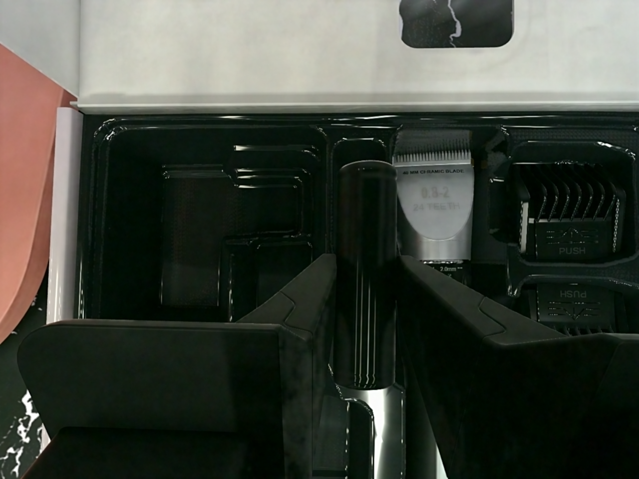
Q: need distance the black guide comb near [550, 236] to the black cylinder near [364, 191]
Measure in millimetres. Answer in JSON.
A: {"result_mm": 109}
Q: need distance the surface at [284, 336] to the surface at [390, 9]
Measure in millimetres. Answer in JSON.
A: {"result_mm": 158}
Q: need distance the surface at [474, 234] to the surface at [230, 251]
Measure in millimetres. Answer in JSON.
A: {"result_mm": 124}
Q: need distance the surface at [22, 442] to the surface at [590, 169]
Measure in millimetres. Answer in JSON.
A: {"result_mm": 347}
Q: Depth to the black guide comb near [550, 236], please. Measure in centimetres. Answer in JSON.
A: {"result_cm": 15.8}
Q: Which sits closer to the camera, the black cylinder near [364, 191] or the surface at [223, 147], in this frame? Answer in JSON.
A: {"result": "black cylinder near [364, 191]"}
